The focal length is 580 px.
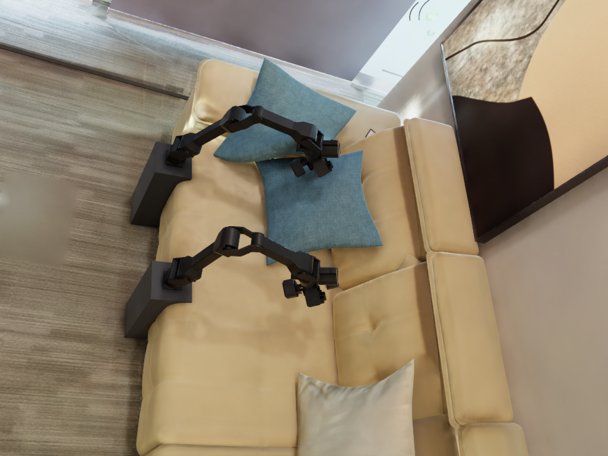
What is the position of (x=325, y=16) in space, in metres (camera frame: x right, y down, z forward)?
(0.112, -1.089, 2.995)

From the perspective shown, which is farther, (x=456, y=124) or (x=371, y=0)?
(x=371, y=0)

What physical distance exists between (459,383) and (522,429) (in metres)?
0.236

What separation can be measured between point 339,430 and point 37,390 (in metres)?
1.072

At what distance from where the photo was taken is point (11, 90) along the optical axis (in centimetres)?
251.6

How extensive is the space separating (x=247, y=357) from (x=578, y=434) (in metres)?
1.036

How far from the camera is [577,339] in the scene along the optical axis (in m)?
1.716

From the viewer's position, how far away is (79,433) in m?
2.032

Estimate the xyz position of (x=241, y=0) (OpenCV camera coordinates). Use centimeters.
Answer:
(-30.7, -112.8, 287.5)

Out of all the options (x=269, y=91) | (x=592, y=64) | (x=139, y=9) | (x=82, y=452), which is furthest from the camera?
(x=139, y=9)

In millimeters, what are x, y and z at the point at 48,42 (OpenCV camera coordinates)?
(-1195, -868, 2715)

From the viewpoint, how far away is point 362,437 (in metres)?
1.748

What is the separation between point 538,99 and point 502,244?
1.674 ft

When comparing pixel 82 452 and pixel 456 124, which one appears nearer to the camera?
pixel 82 452

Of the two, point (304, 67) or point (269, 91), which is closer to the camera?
point (269, 91)

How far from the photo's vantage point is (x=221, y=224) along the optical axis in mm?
2181

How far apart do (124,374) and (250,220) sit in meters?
0.751

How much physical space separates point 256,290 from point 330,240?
12.88 inches

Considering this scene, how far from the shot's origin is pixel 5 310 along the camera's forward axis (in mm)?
2104

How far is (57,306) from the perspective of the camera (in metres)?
2.194

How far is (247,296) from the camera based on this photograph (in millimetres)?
2088

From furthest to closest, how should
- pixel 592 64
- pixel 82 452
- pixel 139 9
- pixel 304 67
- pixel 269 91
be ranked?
pixel 304 67 > pixel 139 9 > pixel 269 91 > pixel 82 452 > pixel 592 64

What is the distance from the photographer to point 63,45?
9.006 feet
